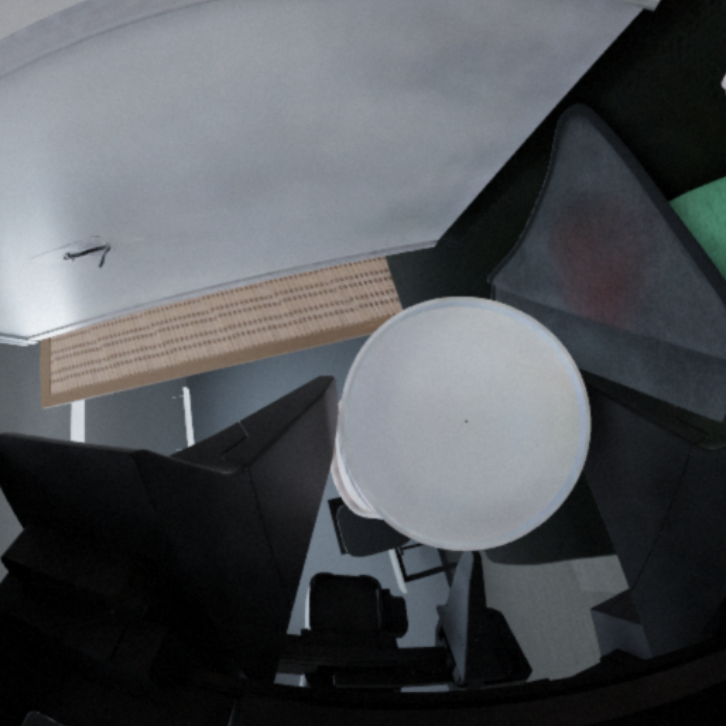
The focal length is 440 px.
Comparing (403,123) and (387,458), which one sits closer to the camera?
(387,458)

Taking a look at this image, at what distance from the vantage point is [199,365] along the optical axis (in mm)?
998

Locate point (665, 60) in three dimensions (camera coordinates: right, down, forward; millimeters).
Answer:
(149, -149, 142)

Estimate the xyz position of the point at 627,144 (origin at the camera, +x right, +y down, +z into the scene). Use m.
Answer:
(0.150, -0.123, 0.195)

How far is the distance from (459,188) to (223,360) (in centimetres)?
80.9

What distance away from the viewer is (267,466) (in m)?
0.067

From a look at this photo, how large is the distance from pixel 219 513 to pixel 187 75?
6.06 inches

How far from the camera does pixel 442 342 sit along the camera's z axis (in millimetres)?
89

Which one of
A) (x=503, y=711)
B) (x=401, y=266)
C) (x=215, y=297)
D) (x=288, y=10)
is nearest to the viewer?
(x=503, y=711)

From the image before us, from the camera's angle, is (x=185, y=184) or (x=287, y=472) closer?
(x=287, y=472)

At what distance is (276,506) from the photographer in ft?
0.231

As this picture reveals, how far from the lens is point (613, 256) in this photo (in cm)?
21.5

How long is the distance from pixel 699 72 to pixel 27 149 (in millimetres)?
303

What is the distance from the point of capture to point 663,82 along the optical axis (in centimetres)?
15.1

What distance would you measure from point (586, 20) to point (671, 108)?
0.230ft

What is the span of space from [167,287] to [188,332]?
66.4 centimetres

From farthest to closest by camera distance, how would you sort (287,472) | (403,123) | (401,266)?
(401,266), (403,123), (287,472)

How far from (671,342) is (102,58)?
280mm

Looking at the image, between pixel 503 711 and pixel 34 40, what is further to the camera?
pixel 34 40

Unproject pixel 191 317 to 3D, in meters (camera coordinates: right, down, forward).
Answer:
(-0.429, -0.110, 1.030)

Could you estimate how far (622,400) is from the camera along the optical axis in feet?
0.250

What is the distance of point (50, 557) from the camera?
41 mm

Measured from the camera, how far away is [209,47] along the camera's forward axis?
11.8 centimetres
